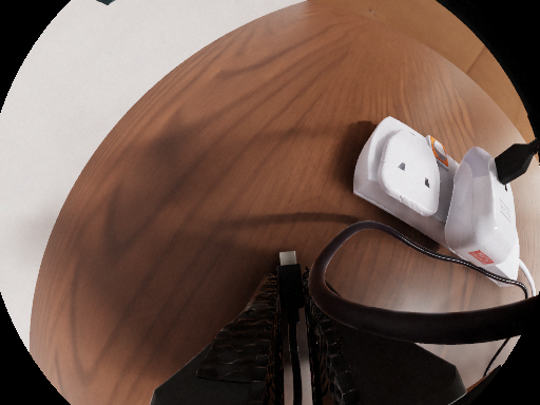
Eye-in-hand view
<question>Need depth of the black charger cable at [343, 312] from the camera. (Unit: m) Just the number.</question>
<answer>0.027</answer>
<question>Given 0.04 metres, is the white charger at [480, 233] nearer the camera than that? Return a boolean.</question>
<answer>False</answer>
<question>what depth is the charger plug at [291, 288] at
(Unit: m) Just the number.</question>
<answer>0.088</answer>
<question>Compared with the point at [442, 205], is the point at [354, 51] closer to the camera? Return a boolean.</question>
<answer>False</answer>
